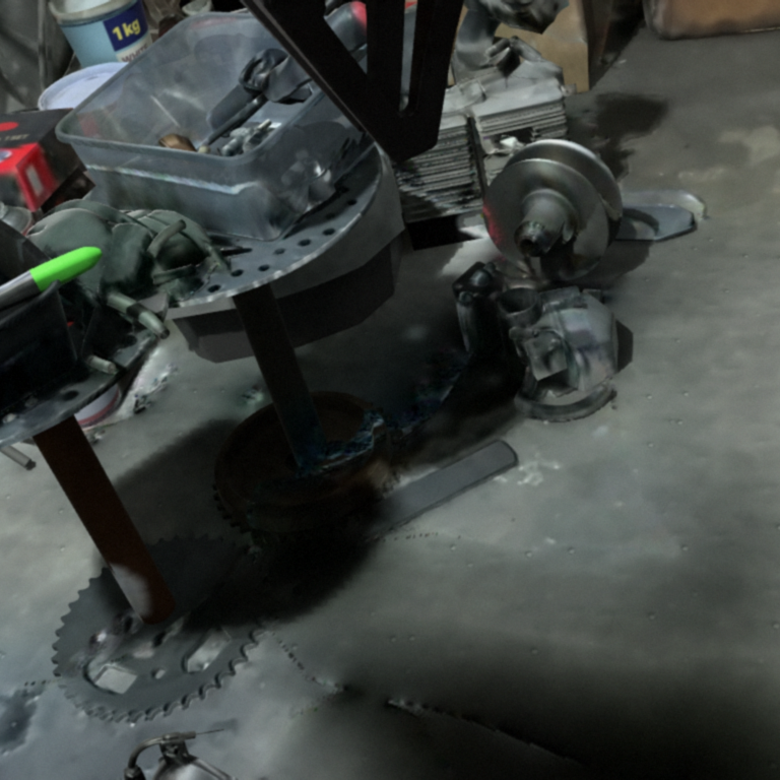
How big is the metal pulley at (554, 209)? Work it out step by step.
Real size: about 10.9 cm
Endpoints: (502, 170), (607, 248)
Apparent size = sqrt((607 - 502)^2 + (248 - 170)^2) = 131 px
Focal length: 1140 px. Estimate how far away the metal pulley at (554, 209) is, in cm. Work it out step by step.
Depth = focal length * real size / apparent size = 1140 * 10.9 / 131 = 94.9 cm
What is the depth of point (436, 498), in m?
0.829
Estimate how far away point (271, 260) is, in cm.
66.6
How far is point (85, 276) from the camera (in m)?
0.632
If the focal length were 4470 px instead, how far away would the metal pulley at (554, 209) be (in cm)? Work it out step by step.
Depth = focal length * real size / apparent size = 4470 * 10.9 / 131 = 371.9 cm
